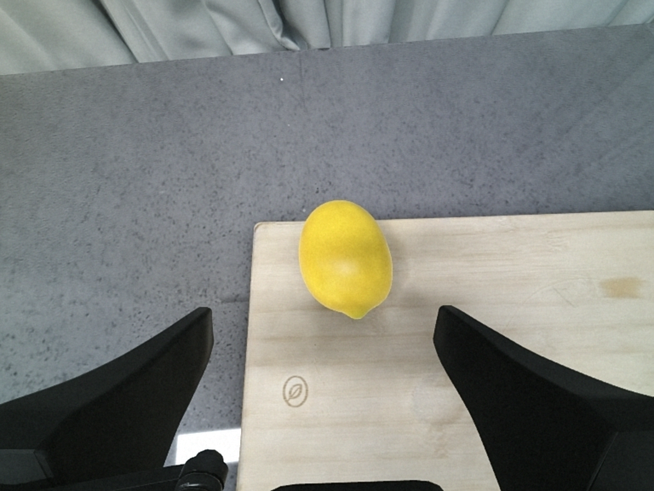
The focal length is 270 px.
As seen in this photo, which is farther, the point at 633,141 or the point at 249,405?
the point at 633,141

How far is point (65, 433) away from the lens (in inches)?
2.00

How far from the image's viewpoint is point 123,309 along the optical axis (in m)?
0.236

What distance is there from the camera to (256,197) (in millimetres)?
273

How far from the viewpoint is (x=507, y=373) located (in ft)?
0.261

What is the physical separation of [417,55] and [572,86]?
184mm

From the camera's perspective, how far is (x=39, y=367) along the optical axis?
0.725ft

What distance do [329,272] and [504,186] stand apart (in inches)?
8.71

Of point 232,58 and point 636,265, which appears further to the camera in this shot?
point 232,58

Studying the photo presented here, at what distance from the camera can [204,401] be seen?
0.211m

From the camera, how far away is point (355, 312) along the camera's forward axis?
6.78 inches

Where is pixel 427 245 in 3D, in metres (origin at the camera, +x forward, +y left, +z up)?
(0.232, -0.087, 0.000)

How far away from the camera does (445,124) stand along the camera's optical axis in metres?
0.302

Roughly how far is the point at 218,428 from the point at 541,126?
42.9 cm

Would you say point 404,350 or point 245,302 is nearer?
point 404,350

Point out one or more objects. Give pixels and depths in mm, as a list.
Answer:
- yellow lemon (336, 262): 165 mm

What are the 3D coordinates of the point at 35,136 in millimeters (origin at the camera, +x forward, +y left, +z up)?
(305, 330, 123)

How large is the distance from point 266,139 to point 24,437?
0.292 metres
